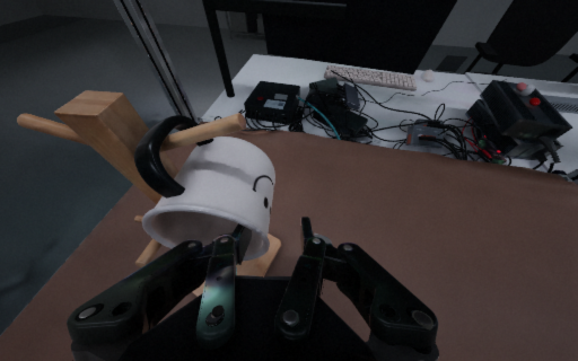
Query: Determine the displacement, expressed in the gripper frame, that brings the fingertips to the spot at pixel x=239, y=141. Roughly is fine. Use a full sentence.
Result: Measured from the fingertips in the gripper frame, the spot at pixel x=239, y=141 lies 0.04m left, 0.08m up and 0.02m forward.
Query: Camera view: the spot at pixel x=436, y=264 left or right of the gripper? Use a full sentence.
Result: To line up with the spot at pixel x=436, y=264, the gripper must shift right.
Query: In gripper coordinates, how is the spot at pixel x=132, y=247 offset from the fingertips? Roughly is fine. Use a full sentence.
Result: To land the fingertips on the spot at pixel x=132, y=247, translate the gripper 0.33m left, 0.15m down and 0.19m forward.
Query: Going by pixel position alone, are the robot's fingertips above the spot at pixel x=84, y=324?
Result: Yes.
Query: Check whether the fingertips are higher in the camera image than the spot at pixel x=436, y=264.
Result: Yes.
